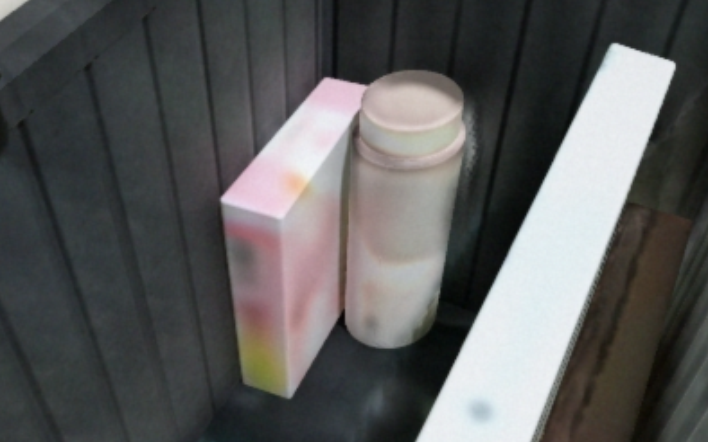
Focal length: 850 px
What distance separates the brown rectangular panel at pixel (x=595, y=380) from the camera? Reply in plain English.
Answer: The brown rectangular panel at pixel (x=595, y=380) appears at a camera distance of 137 mm.
Tell me the distance from the viewpoint to the beige cosmetic container at pixel (x=410, y=196). Reply in plain English.
Answer: The distance between the camera and the beige cosmetic container at pixel (x=410, y=196) comes out to 203 mm.
What is the distance between the camera and the surface at (x=218, y=295)? Reply in plain English.
Answer: The distance between the lens and the surface at (x=218, y=295) is 205 mm.
Let me know the depth of the surface at (x=209, y=153). Reply in plain English.
Answer: The photo places the surface at (x=209, y=153) at a depth of 178 mm.
Tell me if the surface at (x=703, y=38) is nearer to the camera than 120 mm. Answer yes or no.
Answer: no
Compared with the surface at (x=428, y=6), is the surface at (x=631, y=97) closer to the camera? Answer yes or no.
Answer: yes
Does the gap between the lens and the surface at (x=584, y=9) exceed 110 mm? Answer yes or no.
Answer: yes
How far does the beige cosmetic container at pixel (x=410, y=196) sit from the brown rectangular panel at pixel (x=595, y=380)? Reply in plain English.
Answer: The segment joining the brown rectangular panel at pixel (x=595, y=380) and the beige cosmetic container at pixel (x=410, y=196) has a length of 78 mm.
